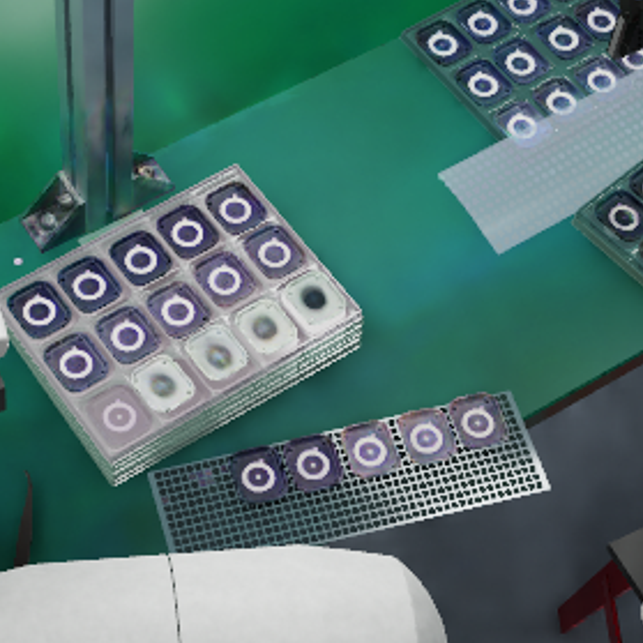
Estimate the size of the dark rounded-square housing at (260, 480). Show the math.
Real size ≈ 4.3 cm
Edge pixels: (249, 447), (268, 502)
Apparent size = sqrt((268 - 249)^2 + (502 - 447)^2) = 58 px
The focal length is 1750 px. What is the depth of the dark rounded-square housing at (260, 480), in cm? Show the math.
Depth = focal length * real size / apparent size = 1750 * 4.3 / 58 = 129.7 cm
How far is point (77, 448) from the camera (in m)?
1.258
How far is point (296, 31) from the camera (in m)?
1.480
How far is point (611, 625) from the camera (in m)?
1.820
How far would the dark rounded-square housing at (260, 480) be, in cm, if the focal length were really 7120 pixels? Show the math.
Depth = focal length * real size / apparent size = 7120 * 4.3 / 58 = 527.9 cm
